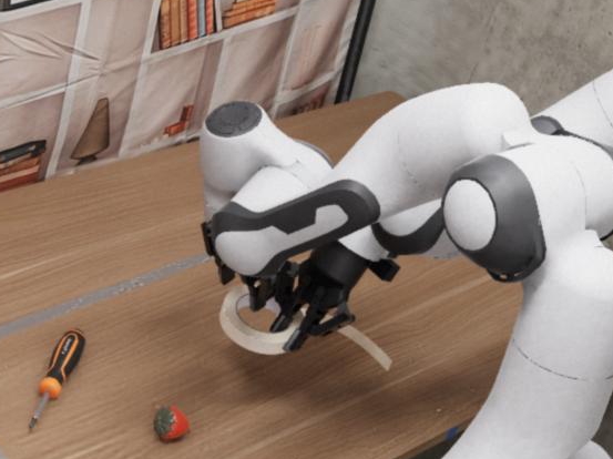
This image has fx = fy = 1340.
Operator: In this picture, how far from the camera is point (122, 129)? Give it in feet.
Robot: 7.4 ft
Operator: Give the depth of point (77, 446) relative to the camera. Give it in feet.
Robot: 5.7 ft
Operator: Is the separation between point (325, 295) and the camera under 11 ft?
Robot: yes
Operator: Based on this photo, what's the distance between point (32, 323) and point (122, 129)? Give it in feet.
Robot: 1.5 ft
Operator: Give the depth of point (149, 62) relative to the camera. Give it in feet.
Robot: 7.2 ft
